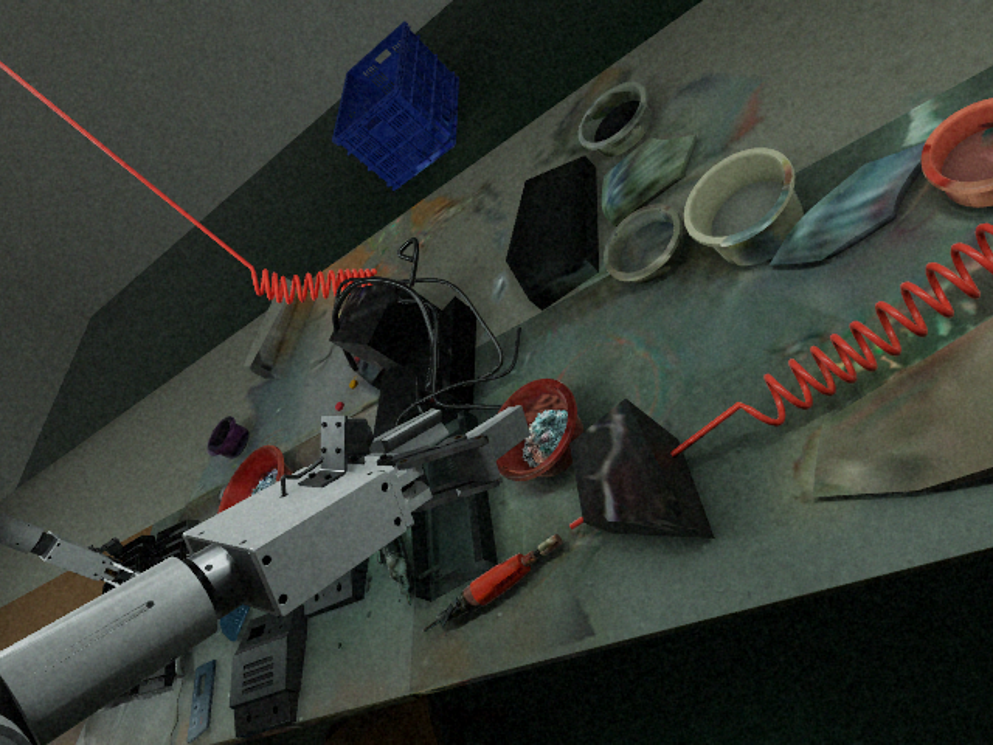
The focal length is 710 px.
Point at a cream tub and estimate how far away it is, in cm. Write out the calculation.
Position in the image: (753, 214)
Opposite edges: (715, 248), (783, 153)
Span in the image = √((783 − 715)² + (248 − 153)²) = 117 px
Actual span ≈ 16.4 cm
Depth = focal length × actual span ÷ span in the image = 710 × 16.4 ÷ 117 = 99.5 cm
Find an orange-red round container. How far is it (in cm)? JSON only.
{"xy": [961, 160], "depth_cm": 89.8}
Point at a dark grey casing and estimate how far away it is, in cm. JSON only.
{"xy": [290, 643], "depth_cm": 129.2}
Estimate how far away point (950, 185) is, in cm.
85.5
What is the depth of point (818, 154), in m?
1.086
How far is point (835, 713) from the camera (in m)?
1.408
